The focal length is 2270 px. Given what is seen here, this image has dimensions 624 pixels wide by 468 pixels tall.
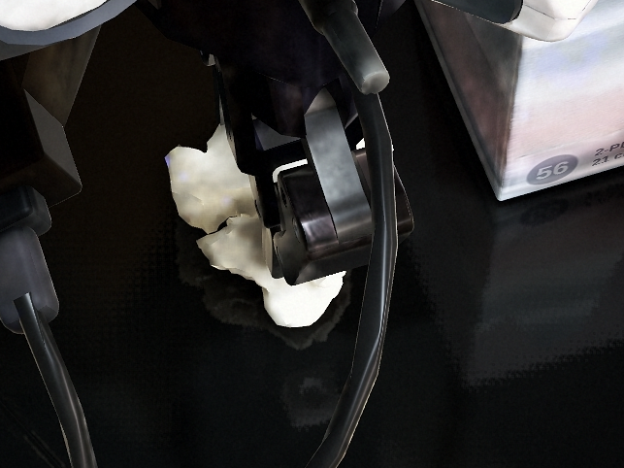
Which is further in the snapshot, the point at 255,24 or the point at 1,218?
the point at 255,24

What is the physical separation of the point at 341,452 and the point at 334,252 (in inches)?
3.46

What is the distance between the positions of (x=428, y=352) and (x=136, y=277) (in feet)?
0.286

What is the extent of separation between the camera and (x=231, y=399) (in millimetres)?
639

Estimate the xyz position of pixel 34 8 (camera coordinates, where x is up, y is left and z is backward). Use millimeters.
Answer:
(36, 44, -358)

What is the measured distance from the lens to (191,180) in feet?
2.091

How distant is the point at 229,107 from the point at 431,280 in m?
0.125

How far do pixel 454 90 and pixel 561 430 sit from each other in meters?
0.109

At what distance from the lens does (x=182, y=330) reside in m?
0.649

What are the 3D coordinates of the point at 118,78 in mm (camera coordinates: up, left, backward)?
(47, 58, -688)

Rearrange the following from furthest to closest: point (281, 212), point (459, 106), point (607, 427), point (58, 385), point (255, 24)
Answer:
point (459, 106), point (607, 427), point (281, 212), point (255, 24), point (58, 385)

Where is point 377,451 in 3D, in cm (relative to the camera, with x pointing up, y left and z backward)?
(-6.0, -1.8, -63.2)

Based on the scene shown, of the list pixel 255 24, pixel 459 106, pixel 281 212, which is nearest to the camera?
pixel 255 24

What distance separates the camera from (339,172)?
0.531 m

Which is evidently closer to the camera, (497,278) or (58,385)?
(58,385)

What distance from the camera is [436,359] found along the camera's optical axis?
0.645 meters

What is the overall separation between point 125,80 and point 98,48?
14 mm

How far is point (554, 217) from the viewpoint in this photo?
0.667 metres

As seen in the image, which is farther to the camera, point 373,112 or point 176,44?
point 176,44

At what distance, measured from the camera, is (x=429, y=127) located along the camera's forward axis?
681 mm

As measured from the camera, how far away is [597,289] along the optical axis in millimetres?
656

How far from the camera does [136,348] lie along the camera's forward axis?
2.121 ft

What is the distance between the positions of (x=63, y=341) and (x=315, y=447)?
0.079m
